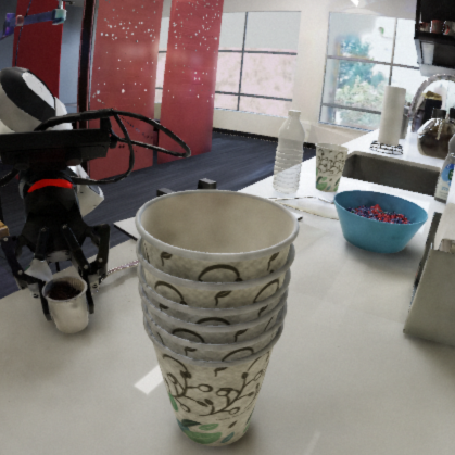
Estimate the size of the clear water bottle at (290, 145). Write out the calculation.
Physical span: about 18.4 cm
Edge pixels: (284, 194), (294, 116)
Span in the image = sqrt((294 - 284)^2 + (194 - 116)^2) = 79 px
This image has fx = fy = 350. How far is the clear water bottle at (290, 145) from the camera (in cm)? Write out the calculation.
Distance from the camera = focal length * physical span / span in the image = 350 * 18.4 / 79 = 81.5 cm
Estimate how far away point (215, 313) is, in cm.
15.3
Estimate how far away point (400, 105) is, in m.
1.55
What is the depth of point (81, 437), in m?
0.19
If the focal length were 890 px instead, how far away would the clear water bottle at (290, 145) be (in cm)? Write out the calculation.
Distance from the camera = focal length * physical span / span in the image = 890 * 18.4 / 79 = 207.3 cm
